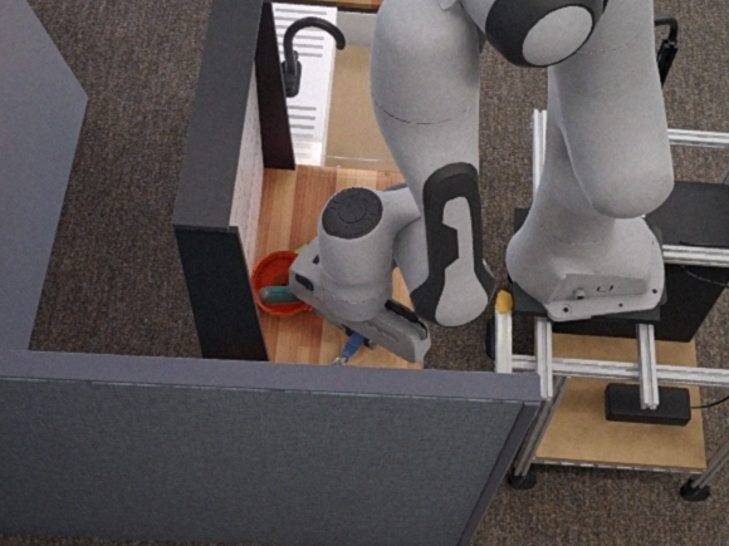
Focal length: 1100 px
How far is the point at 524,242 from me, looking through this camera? 150 cm
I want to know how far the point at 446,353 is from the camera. 210 cm
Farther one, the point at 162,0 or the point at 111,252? The point at 162,0
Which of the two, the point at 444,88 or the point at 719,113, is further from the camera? The point at 719,113
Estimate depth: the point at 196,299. 133 cm
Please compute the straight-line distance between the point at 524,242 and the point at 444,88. 50 cm
